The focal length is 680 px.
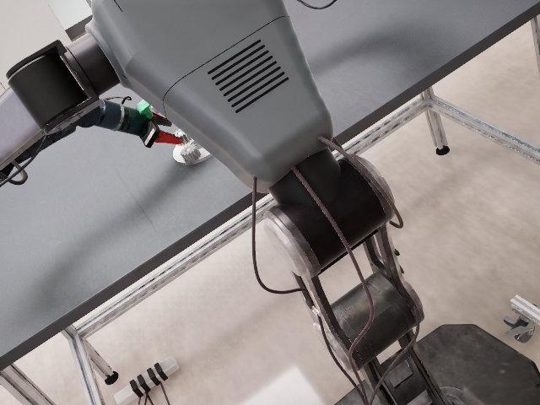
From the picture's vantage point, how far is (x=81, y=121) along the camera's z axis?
138.2 centimetres

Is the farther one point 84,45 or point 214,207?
point 214,207

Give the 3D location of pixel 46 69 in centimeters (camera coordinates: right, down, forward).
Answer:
(-33.5, -19.9, 101.2)

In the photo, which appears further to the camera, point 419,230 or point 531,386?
point 419,230

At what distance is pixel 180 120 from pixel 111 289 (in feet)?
1.61

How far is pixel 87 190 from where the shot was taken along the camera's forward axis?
5.504 feet

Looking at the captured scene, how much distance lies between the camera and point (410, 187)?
2.60m

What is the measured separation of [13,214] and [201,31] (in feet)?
3.19

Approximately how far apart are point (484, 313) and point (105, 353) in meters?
1.39

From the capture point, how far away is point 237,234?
2.40 m

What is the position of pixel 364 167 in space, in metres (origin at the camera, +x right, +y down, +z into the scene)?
(0.143, -0.053, 1.015)

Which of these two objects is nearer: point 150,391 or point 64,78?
point 64,78

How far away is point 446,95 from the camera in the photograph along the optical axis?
2959 mm

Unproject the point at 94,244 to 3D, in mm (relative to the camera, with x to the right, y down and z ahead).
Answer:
(-388, 92, 1488)

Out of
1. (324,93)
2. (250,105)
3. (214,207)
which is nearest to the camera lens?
(250,105)

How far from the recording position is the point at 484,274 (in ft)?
7.10

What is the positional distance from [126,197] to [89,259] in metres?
0.20

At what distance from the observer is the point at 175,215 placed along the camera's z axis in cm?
145.1

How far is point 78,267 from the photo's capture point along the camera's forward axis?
1444 millimetres

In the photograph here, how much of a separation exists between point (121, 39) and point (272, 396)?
144.4 cm

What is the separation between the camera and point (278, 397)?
2.11 metres

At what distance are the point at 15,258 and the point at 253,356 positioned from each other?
3.184 feet

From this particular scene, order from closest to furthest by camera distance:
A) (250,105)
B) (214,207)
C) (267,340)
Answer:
1. (250,105)
2. (214,207)
3. (267,340)
